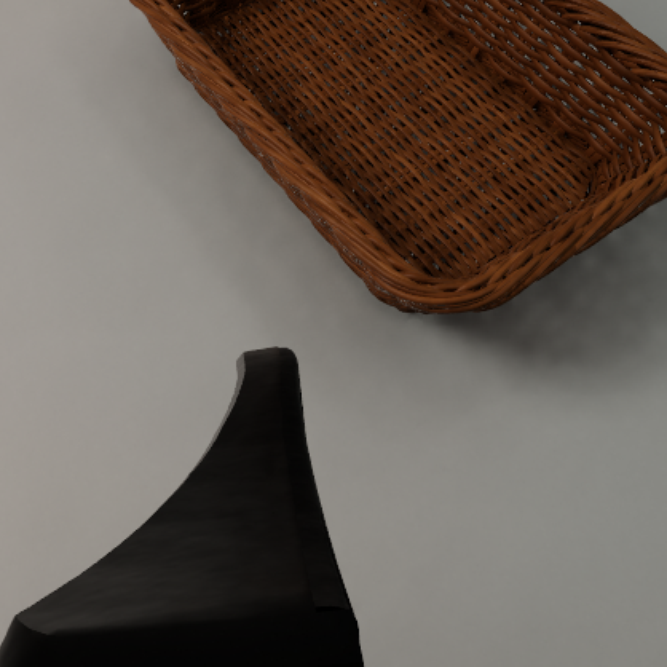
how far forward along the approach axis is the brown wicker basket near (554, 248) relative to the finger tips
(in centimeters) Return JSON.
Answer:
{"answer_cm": 21.8}
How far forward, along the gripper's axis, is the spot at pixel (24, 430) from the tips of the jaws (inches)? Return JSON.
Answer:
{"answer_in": 9.2}
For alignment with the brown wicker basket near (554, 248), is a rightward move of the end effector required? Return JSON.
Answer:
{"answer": true}
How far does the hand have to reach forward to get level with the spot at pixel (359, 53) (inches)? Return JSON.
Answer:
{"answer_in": 16.0}
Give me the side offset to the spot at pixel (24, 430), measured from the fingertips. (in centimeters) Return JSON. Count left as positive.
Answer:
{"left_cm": 13.9}
